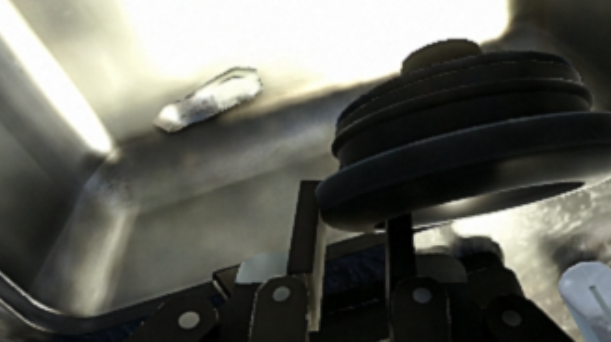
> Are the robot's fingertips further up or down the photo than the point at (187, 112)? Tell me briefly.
The robot's fingertips are further down in the photo.
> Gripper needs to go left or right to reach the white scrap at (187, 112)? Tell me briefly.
To grasp the white scrap at (187, 112), the jaws have to slide left.
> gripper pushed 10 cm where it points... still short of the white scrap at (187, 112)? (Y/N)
Y
